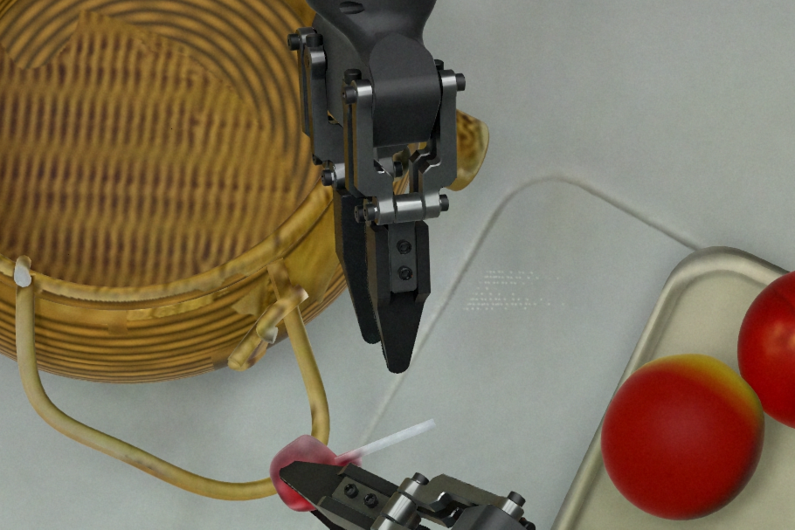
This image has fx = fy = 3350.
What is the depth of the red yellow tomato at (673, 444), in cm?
143.3
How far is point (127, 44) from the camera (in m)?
1.498
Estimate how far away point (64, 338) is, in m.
1.361
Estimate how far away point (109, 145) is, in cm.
149.0
